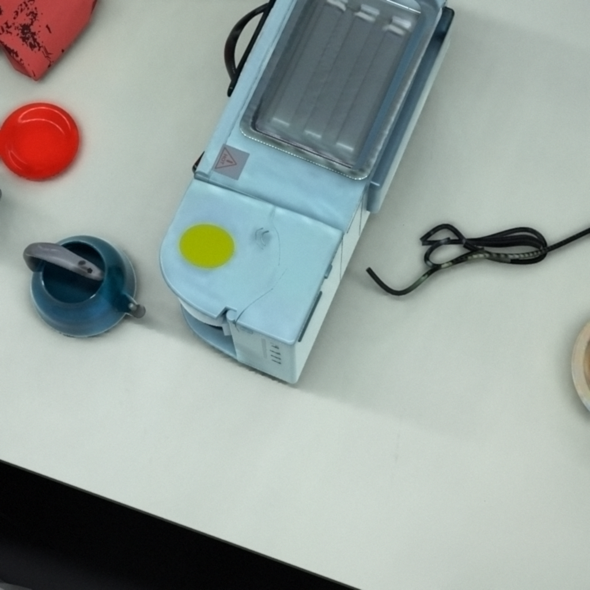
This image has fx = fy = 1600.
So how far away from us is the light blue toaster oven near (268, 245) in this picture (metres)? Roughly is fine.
~1.7 metres
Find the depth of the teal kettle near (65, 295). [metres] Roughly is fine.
~1.9 metres
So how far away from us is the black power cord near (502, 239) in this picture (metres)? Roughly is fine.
~1.9 metres
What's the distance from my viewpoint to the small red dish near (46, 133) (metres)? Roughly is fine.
~2.0 metres
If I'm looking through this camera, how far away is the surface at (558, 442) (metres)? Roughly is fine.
~1.9 metres
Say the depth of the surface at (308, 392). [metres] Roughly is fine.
~1.9 metres
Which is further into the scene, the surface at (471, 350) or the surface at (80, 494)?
the surface at (80, 494)
